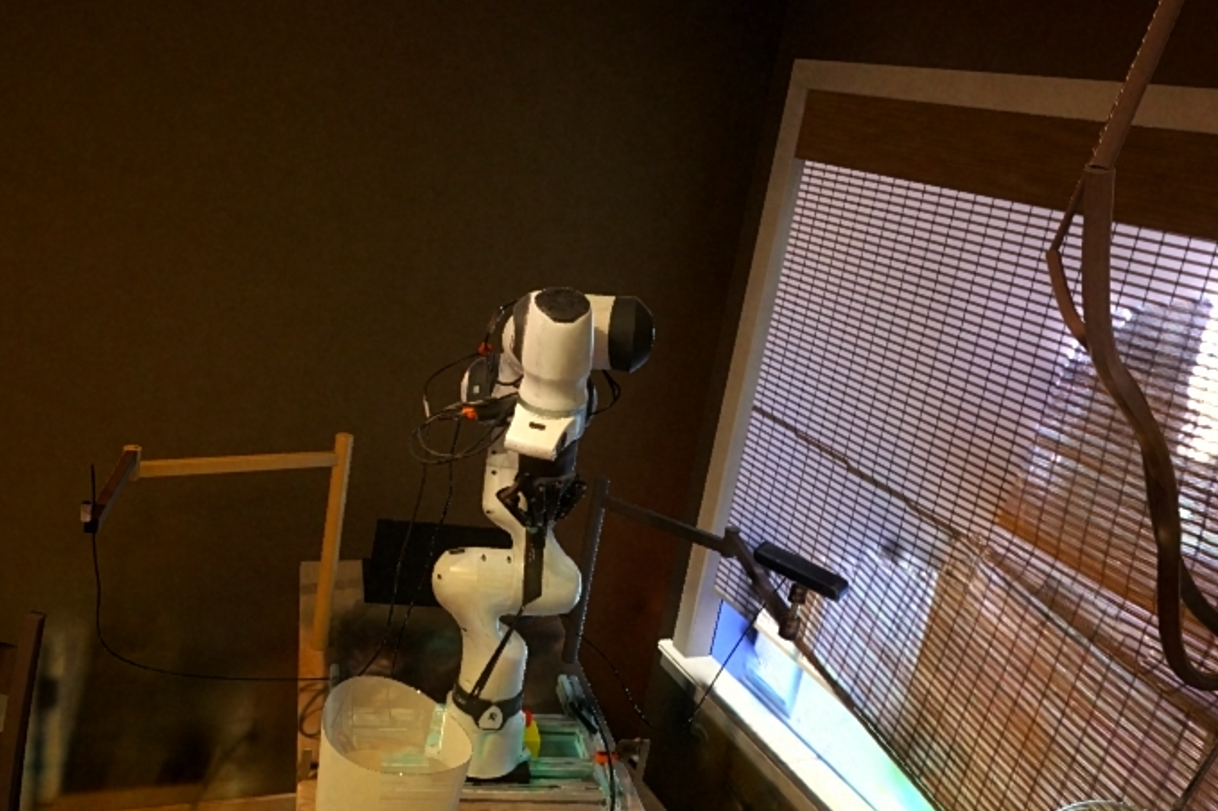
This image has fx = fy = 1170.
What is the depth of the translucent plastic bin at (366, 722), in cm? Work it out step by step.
Physical span ≈ 19.3 cm
Opposite edges: (315, 798), (457, 809)
Span in pixels = √((457 − 315)² + (809 − 798)²) = 142 px
Distance = focal length × physical span / span in pixels = 1170 × 19.3 / 142 = 159.0 cm
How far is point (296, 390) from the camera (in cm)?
271.4
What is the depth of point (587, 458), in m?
3.112
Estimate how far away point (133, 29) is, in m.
2.349
